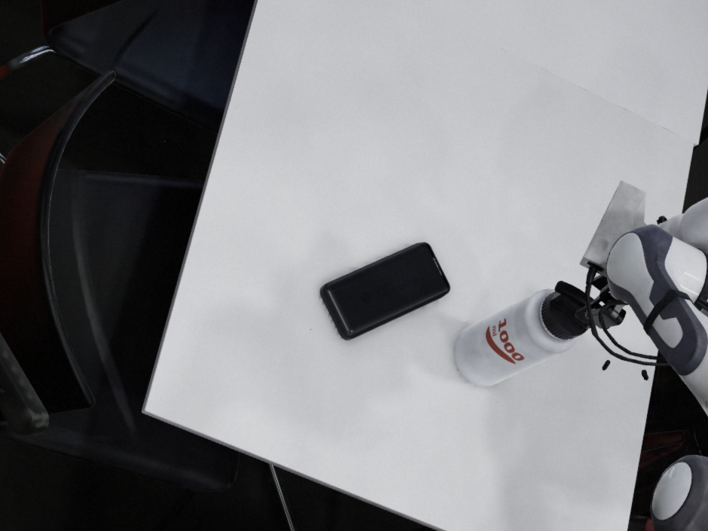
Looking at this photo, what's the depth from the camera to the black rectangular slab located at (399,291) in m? 3.34 m
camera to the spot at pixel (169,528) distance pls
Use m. 3.89 m
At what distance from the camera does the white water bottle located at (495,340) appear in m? 3.28 m
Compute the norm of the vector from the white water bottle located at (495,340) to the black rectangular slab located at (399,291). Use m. 0.16 m
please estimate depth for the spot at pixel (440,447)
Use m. 3.33 m
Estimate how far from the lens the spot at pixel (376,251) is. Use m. 3.37 m
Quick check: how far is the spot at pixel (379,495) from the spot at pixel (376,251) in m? 0.36 m
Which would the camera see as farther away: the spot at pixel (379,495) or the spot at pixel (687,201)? the spot at pixel (687,201)
